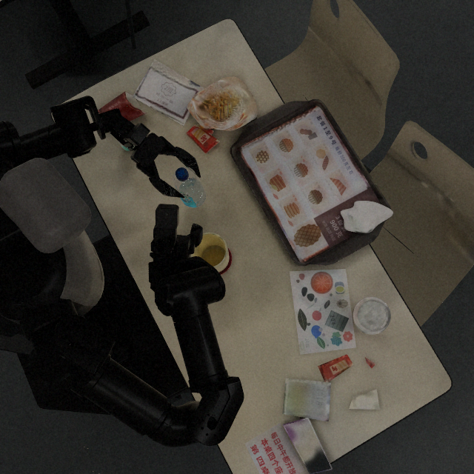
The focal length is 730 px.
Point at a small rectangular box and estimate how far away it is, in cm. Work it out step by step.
Position in the image: (315, 449)
Edges: (297, 451), (319, 440)
Apparent span = √((319 − 297)² + (451 − 440)²) = 25 px
Real span ≈ 6.0 cm
Distance = focal length × real span / apparent span = 730 × 6.0 / 25 = 175.2 cm
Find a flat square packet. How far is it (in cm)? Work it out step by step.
Position in the image: (301, 404)
Edges: (283, 397), (329, 401)
Apparent span = √((329 − 283)² + (401 − 397)²) = 46 px
Real span ≈ 11.4 cm
Distance = focal length × real span / apparent span = 730 × 11.4 / 46 = 180.9 cm
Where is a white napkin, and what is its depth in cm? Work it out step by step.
Position in the image: (355, 216)
Edges: (345, 228), (382, 204)
Apparent span = √((382 − 345)² + (228 − 204)²) = 44 px
Real span ≈ 11.3 cm
Distance = focal length × real span / apparent span = 730 × 11.3 / 44 = 187.5 cm
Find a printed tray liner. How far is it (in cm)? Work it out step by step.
Position in the image: (309, 192)
Edges: (280, 125), (344, 239)
Apparent span = √((344 − 280)² + (239 − 125)²) = 131 px
Real span ≈ 36.4 cm
Distance = focal length × real span / apparent span = 730 × 36.4 / 131 = 202.8 cm
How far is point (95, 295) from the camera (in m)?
1.535
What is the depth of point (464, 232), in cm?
207.3
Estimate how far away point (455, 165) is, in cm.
185.2
